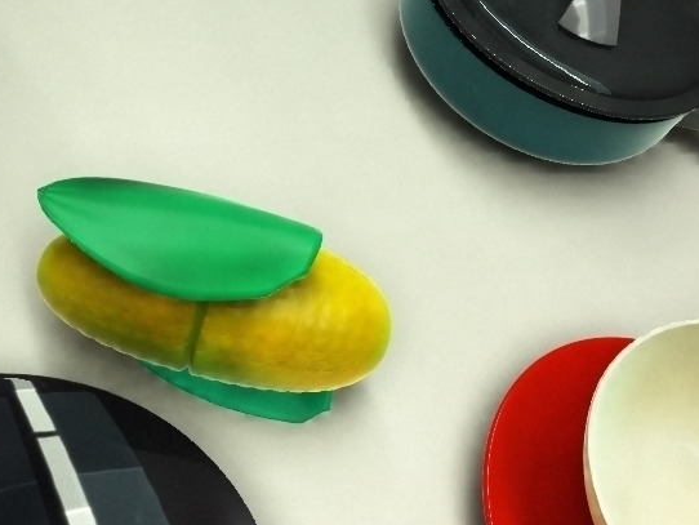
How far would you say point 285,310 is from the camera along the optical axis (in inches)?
6.06

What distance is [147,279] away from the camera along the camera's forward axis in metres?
0.147

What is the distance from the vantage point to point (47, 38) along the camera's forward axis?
225mm

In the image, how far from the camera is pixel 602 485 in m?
0.182

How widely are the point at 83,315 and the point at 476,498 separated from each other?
4.11 inches

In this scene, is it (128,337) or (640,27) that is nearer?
(128,337)

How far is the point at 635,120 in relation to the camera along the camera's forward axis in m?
0.226

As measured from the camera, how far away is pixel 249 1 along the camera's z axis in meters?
0.255

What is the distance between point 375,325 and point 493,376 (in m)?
0.054

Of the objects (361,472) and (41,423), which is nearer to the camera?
(41,423)

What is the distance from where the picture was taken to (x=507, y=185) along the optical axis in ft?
0.789

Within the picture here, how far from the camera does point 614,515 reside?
0.182 m

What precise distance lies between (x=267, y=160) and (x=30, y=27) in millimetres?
84

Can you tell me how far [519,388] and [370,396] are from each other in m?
0.038

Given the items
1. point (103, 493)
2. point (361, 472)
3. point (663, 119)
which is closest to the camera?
point (103, 493)

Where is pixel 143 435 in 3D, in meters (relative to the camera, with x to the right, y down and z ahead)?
(-0.045, 0.038, 0.161)

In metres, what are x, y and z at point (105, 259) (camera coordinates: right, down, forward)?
(-0.049, 0.000, 0.146)

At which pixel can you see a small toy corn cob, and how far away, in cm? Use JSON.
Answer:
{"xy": [159, 292], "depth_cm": 14.6}
